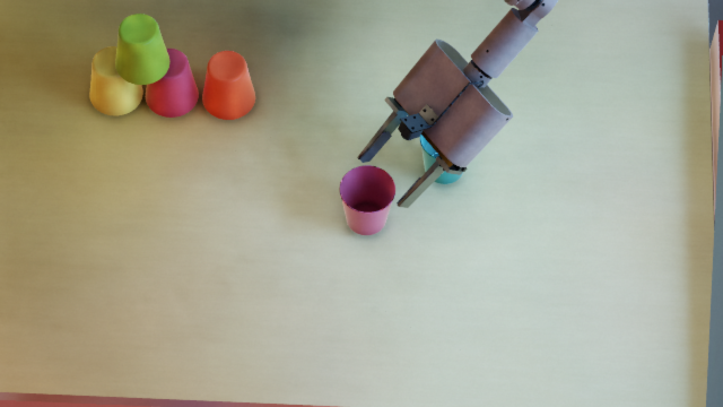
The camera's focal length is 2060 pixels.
Question: How far back from the lens is the pink plastic cup at <367, 192>? Give it in cm.
Answer: about 284 cm

Question: What distance separates the yellow plastic cup at <114, 94> from the camera? Give it in cm.
Answer: about 289 cm

Question: How far off is the orange red plastic cup at <234, 94> from whoever took this picture? Give it in cm.
Answer: about 289 cm

Question: Camera-to-green plastic cup at <133, 59> range? Give it in cm.
Answer: about 282 cm

